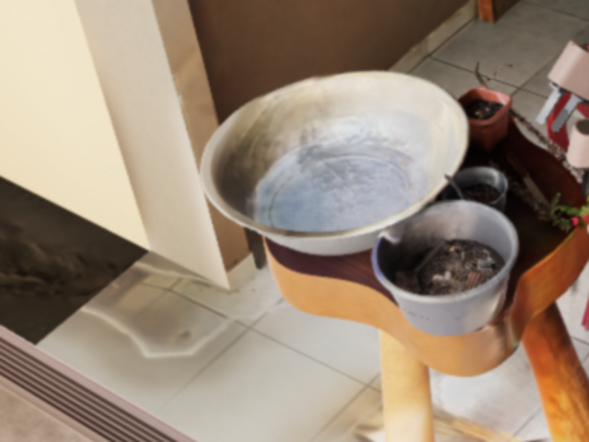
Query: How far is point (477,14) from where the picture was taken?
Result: About 19.0 ft.
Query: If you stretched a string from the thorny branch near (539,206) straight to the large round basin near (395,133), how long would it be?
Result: About 1.4 ft.
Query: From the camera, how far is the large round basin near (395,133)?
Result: About 13.0 ft.
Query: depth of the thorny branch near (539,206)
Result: About 12.2 ft.
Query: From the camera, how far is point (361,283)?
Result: About 12.0 ft.
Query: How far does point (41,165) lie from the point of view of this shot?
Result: About 17.4 ft.
